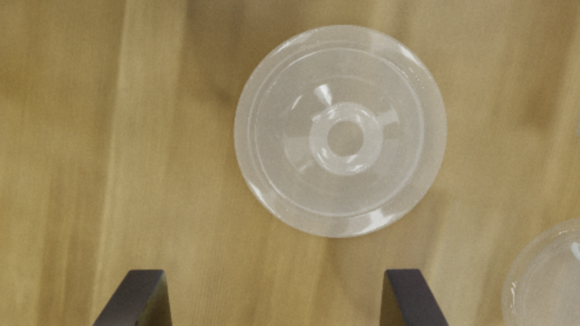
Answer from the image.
- Depth to the clear plastic lid @ <338, 95>, please.
- About 15.9 cm
- Can you tell if the point at <40, 110> is more than 39 cm away from the camera?
- No
- What's the range from the camera to the point at <347, 249>?
- About 19.2 cm
- Tell me how far into the scene the point at <316, 322> sits, measured from the camera.
- About 19.8 cm
- Could you tell me how far apart the point at <228, 258> and the clear plastic lid @ <338, 95> really are?
- About 9.5 cm
- Tell me how far into the scene the point at <152, 18> sits, measured from the camera.
- About 17.7 cm
